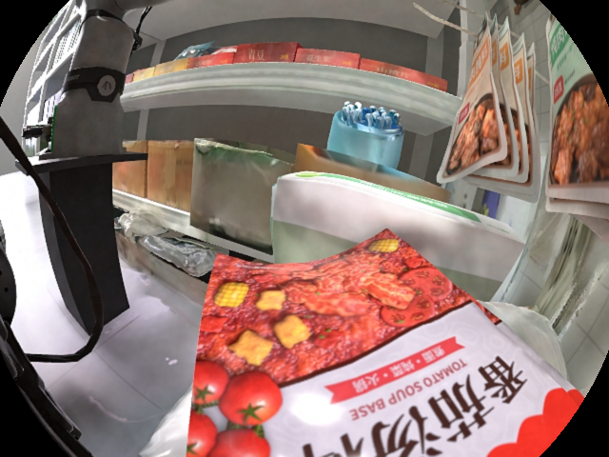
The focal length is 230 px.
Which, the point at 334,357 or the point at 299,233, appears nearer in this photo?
the point at 334,357

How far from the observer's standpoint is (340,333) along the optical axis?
99 mm

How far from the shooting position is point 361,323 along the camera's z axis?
0.104 meters

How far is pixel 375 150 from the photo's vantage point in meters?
0.309

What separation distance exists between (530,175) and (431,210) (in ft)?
0.317

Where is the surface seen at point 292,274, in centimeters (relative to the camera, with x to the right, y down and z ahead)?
(-0.8, 3.1, 15.2)

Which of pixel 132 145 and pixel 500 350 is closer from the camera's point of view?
pixel 500 350

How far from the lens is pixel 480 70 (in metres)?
0.124

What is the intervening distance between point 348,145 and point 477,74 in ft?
0.692

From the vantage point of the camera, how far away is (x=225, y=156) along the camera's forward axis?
389mm

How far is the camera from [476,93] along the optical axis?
13.5 cm

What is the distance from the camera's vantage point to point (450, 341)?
8.1cm

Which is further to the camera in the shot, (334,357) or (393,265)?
(393,265)

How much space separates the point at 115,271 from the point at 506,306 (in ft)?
2.087

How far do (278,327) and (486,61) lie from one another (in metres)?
0.248

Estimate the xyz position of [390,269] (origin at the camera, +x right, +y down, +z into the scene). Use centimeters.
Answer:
(5.7, 2.7, 14.1)

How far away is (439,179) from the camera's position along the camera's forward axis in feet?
0.676
